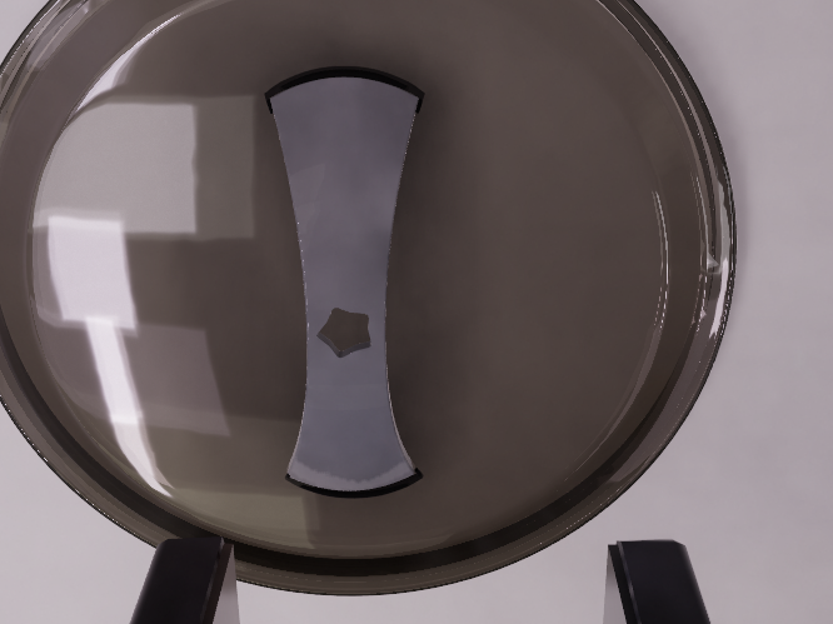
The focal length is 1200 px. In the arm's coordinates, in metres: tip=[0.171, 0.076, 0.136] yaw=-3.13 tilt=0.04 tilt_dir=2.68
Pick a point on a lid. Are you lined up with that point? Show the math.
Lid: at (243, 149)
Going straight down, the gripper lands at: (412, 336)
Error right in the picture ~ -0.023 m
Error up in the picture ~ 0.028 m
Picture right, in the arm's axes = (cos(yaw), sin(yaw)) = (cos(-3.13), sin(-3.13)) = (-1.000, -0.012)
Picture up, in the arm's axes = (-sin(yaw), cos(yaw)) = (0.012, -1.000)
Move = error right * picture right + error up * picture up = -0.023 * (-1.000, -0.012) + 0.028 * (0.012, -1.000) = (0.023, -0.028) m
Target = tip + move = (0.171, 0.076) + (0.023, -0.028) = (0.194, 0.048) m
Distance to move = sqrt(0.023**2 + (-0.028)**2) = 0.036 m
Lined up (within 0.02 m)? 0.036 >= 0.02, so no
